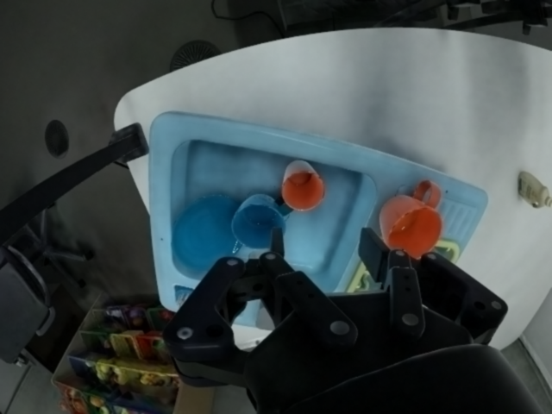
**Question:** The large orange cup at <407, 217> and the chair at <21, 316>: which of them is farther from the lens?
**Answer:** The chair

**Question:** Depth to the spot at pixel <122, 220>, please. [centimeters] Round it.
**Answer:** Around 111 cm

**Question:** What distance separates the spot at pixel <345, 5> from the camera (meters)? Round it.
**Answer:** Around 0.55 m

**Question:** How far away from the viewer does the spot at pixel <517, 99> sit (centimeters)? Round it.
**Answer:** Around 25 cm

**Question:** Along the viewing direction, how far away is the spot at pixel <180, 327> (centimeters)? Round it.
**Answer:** Around 7 cm

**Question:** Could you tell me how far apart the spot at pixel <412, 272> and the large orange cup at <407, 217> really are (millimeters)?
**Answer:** Around 156 mm

